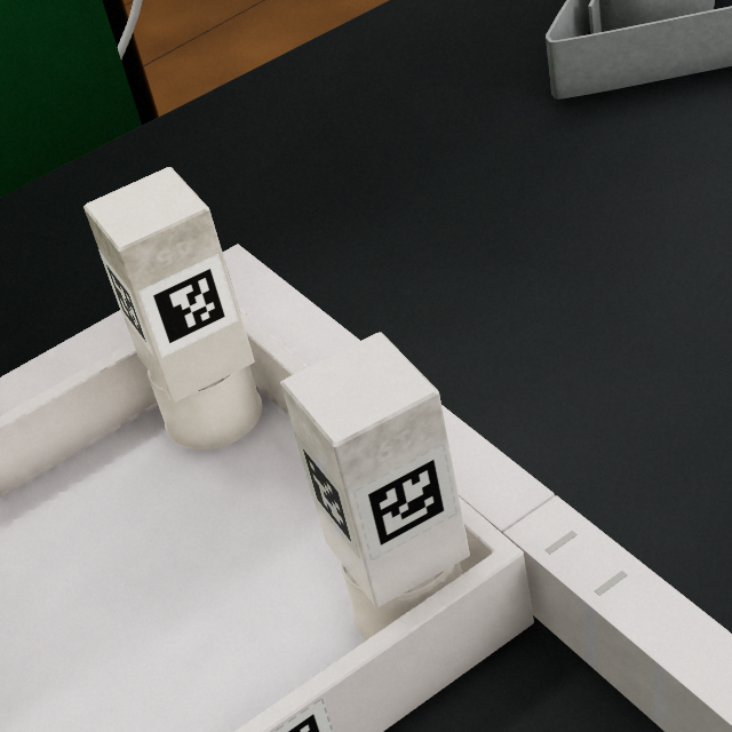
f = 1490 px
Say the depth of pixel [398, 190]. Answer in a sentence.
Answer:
It's about 59.5 centimeters away.
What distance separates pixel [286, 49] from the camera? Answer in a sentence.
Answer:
It's 218.4 centimeters away.
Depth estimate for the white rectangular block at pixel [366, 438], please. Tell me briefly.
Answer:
Roughly 36.1 centimeters from the viewpoint.
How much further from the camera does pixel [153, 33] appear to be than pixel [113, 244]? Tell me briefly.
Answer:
Approximately 185.4 centimeters.
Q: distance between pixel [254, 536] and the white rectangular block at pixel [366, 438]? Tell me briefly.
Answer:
Approximately 11.0 centimeters.
